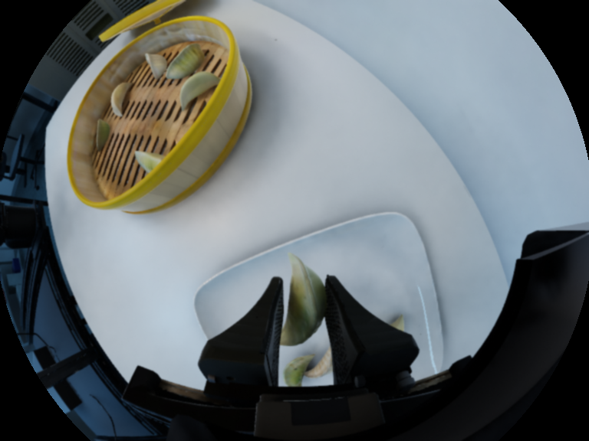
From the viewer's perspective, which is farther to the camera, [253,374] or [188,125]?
[188,125]

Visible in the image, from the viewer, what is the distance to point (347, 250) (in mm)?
189

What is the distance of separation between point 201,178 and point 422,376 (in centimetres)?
34.1

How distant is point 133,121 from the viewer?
185 millimetres

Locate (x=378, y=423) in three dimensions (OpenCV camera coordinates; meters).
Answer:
(0.016, 0.039, 0.024)

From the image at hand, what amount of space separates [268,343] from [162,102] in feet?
0.874

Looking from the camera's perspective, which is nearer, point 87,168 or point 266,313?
point 266,313

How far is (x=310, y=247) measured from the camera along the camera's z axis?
187mm

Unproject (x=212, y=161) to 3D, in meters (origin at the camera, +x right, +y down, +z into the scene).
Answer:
(-0.080, -0.058, 0.187)

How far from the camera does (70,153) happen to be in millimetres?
145

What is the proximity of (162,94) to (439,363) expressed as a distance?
1.526ft

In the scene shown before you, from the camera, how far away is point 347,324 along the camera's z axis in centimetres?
7.4

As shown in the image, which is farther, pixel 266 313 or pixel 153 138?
pixel 153 138

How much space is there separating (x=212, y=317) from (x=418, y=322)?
0.724 feet

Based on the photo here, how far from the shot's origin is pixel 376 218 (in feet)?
0.565

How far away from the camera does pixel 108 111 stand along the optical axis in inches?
7.49

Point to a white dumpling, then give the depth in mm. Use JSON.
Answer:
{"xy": [159, 60], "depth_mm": 174}

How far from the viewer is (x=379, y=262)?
18.8 cm

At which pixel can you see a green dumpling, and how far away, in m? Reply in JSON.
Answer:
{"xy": [304, 302], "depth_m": 0.105}
